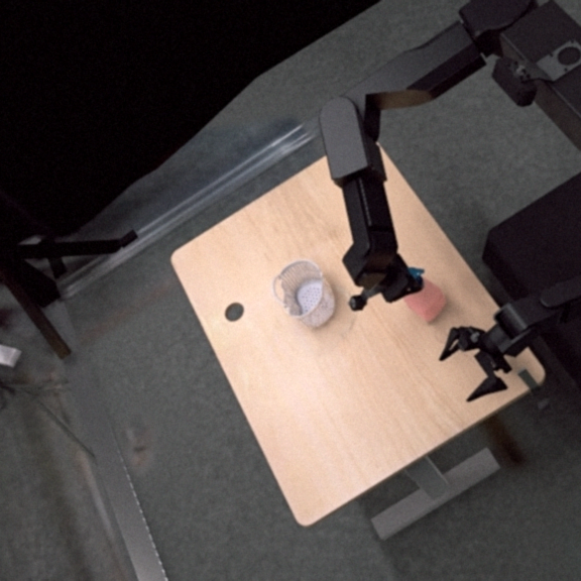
width of the white basket? Measure in feet. Answer in JSON.
=> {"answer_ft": 0.5}
Checking: how far is the pink pump bottle at pixel 432,296 from the white basket at pixel 304,319? Measure in feet. Answer in JSON.
=> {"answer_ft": 1.1}
